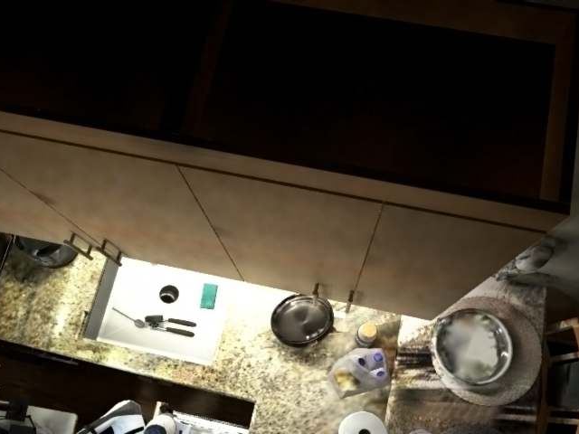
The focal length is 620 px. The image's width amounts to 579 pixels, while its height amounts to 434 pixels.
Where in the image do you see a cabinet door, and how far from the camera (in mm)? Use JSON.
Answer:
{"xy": [283, 220], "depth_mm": 1108}

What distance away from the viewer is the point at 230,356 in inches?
92.22

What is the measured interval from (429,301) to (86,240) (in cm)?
94.9

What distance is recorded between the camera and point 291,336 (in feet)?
7.512

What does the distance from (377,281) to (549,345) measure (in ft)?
6.902

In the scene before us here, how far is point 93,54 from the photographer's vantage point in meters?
1.009

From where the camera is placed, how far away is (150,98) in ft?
3.219

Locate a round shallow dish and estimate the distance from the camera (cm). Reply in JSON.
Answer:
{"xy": [483, 353], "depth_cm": 219.2}

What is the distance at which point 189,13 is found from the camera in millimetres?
1024

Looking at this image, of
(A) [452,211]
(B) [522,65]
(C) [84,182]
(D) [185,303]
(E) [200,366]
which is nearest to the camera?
(A) [452,211]

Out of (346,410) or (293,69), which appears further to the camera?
(346,410)

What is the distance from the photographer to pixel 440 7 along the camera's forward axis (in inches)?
37.48

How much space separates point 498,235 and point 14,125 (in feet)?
2.465

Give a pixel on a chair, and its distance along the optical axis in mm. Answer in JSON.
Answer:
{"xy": [572, 387], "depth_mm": 2118}

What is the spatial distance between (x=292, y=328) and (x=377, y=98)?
4.897ft

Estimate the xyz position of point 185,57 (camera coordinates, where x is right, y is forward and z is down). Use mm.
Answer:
(-152, 908, -234)

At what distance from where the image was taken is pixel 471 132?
3.087ft

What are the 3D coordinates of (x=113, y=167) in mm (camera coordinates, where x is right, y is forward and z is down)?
(-292, 1025, -82)

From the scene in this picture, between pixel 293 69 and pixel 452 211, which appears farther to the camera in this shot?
pixel 293 69

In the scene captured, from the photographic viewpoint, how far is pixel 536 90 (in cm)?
95.6
